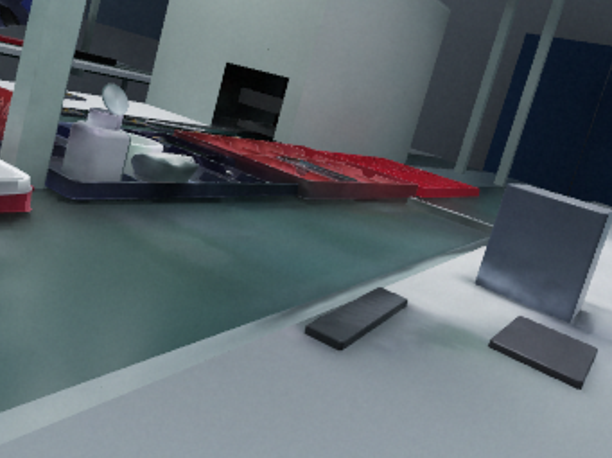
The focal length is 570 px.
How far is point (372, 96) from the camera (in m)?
1.952
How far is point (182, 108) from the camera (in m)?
1.864
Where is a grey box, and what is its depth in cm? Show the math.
Pixel: (557, 263)
Opposite edges: (525, 304), (562, 195)
Size in pixels = √((562 - 525)² + (304 - 195)²) = 115 px
True size ≈ 13.6 cm
Distance from the camera = focal length · true size / size in pixels = 570 · 13.6 / 115 = 67.4 cm
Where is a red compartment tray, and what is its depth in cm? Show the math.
Pixel: (377, 184)
Opposite edges: (176, 129), (380, 197)
Size in pixels = √((380 - 176)² + (197 - 129)²) = 215 px
True size ≈ 46.5 cm
Distance from the camera = focal length · true size / size in pixels = 570 · 46.5 / 215 = 123.3 cm
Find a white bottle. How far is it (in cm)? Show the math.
Pixel: (87, 153)
Opposite edges: (66, 147), (125, 161)
Size in pixels = √((125 - 66)² + (161 - 147)²) = 61 px
True size ≈ 7.1 cm
Distance from the camera = focal length · true size / size in pixels = 570 · 7.1 / 61 = 66.3 cm
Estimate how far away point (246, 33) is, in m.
1.722
